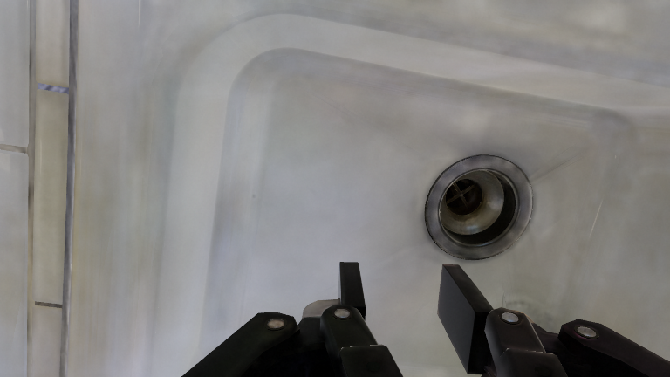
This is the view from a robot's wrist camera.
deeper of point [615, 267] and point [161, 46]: Point [615, 267]
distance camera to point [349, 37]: 26.7 cm
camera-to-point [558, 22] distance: 22.4 cm
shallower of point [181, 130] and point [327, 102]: Point [181, 130]
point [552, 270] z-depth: 46.0 cm
